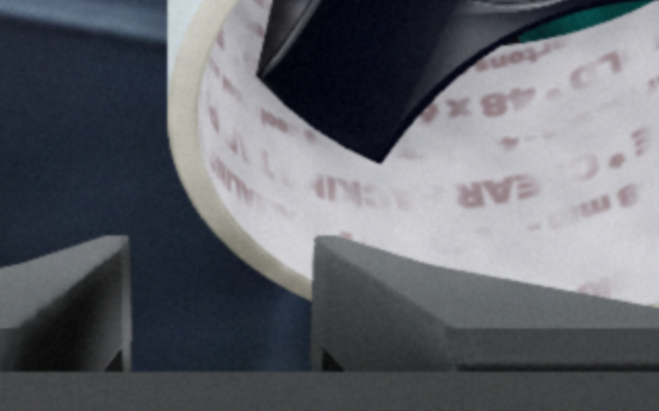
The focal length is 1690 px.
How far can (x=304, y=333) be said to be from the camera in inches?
11.99

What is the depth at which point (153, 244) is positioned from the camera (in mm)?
297

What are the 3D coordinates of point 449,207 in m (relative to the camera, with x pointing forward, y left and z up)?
(0.225, -0.016, 0.000)

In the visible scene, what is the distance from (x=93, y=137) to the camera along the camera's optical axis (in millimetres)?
287

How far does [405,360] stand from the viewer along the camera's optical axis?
115 millimetres

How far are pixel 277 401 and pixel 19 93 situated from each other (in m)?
0.198

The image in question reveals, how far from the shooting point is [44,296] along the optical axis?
0.378 ft

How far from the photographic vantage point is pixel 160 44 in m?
0.277

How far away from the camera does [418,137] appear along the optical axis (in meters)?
0.232

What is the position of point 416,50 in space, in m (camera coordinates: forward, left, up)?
(0.212, -0.011, 0.019)

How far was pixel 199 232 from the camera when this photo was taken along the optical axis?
295mm

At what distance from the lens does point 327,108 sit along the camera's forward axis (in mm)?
213

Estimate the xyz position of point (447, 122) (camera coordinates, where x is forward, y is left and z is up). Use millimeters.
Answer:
(235, -16, 11)
